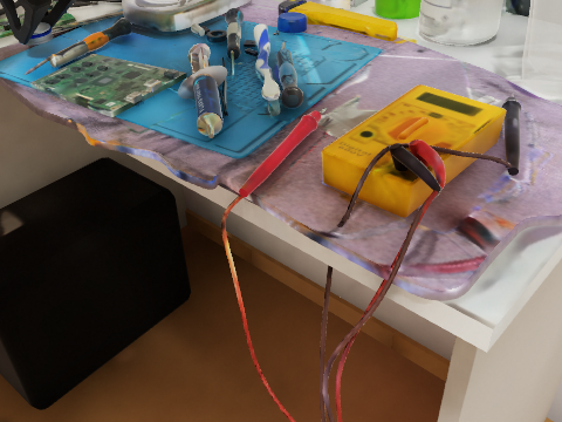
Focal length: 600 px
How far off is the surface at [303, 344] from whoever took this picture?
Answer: 1308 mm
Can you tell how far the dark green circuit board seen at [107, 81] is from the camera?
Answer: 536 mm
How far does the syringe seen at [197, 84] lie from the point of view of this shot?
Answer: 489 mm
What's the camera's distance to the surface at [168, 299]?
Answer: 1340 mm
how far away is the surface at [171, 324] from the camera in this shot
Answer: 1364 mm
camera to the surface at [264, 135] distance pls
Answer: 461 mm
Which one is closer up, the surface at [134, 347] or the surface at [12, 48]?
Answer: the surface at [12, 48]
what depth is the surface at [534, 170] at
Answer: 413 mm
